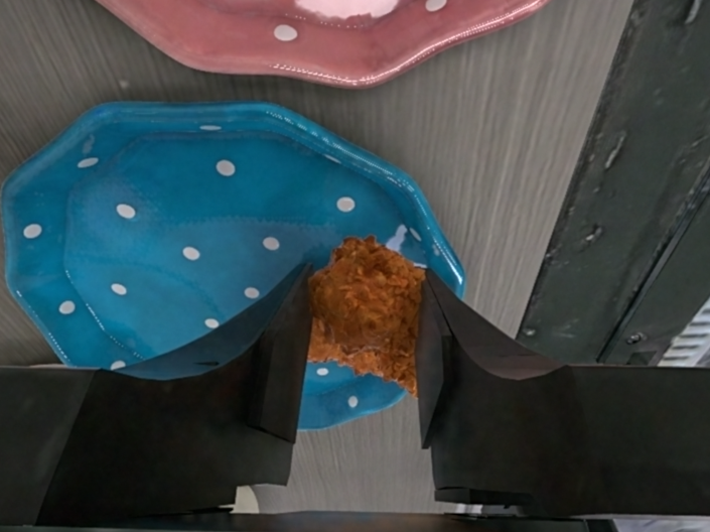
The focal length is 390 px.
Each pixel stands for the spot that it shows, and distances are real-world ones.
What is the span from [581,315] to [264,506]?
1.145 ft

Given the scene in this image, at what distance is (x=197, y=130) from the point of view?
5.61 inches

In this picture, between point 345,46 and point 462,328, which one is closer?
point 462,328

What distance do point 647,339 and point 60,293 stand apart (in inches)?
12.67

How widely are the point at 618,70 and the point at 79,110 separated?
0.199 m

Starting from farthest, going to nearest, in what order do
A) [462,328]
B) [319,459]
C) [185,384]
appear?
1. [319,459]
2. [462,328]
3. [185,384]

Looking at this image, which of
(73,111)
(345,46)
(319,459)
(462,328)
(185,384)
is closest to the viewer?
(185,384)

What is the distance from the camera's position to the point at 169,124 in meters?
0.132

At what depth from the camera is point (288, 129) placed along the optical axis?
12.8cm

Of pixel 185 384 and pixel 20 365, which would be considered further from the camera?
pixel 20 365

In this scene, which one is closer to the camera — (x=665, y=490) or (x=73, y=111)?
(x=665, y=490)

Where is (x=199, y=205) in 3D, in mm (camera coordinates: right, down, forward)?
(-63, -24, 165)

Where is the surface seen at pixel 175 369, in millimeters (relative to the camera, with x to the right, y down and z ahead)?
(-29, 17, 64)

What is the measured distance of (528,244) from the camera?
18.5cm

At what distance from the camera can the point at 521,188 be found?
0.548 feet

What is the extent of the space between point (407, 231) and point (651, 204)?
116mm

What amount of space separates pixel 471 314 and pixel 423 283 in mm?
27

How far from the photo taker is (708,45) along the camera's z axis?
138mm

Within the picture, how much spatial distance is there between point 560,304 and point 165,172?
0.686ft

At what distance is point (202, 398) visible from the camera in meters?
0.060

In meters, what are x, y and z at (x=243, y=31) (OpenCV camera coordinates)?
(-0.032, -0.068, 0.120)

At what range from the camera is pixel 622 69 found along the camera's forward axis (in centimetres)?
14.3

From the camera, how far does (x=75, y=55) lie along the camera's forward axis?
14.0cm
